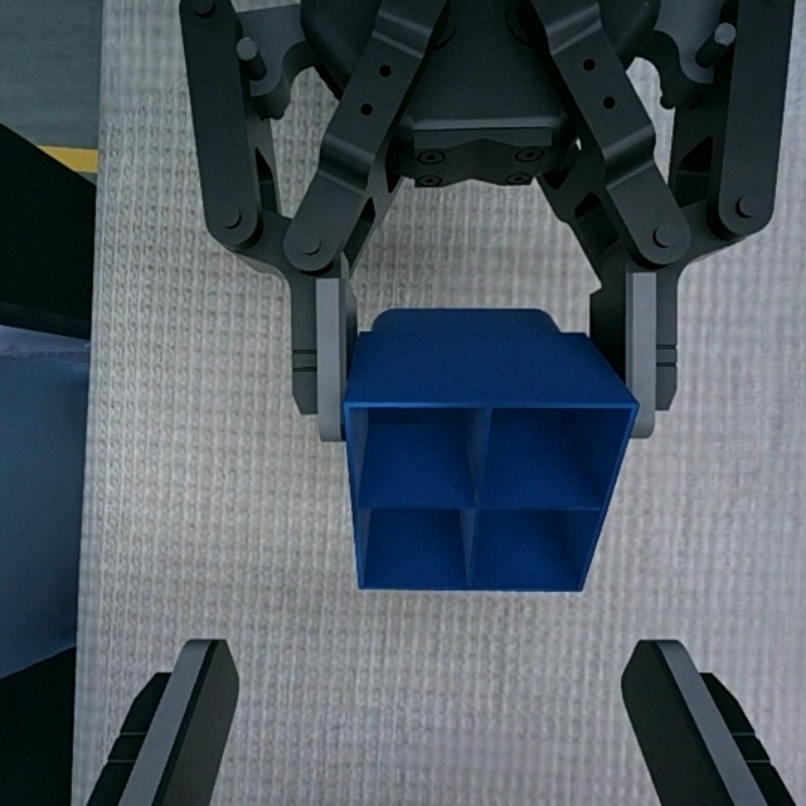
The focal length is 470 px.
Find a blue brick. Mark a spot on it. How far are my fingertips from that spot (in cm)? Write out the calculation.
Where the fingertips would meet: pixel (429, 634), depth ≈ 10.6 cm
Blue brick: pixel (443, 409), depth ≈ 14.3 cm
Forward = object depth - fingertip depth = 14.3 - 10.6 = 3.7 cm
Right of the fingertips ≈ 0.6 cm
Down from the fingertips ≈ -5.0 cm
Distance = sqrt(forward^2 + right^2 + down^2) = sqrt(3.7^2 + 0.6^2 + (-5.0)^2) = 6.2 cm
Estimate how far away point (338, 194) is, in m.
0.106
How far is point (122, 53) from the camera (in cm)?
28.1
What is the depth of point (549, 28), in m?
0.097
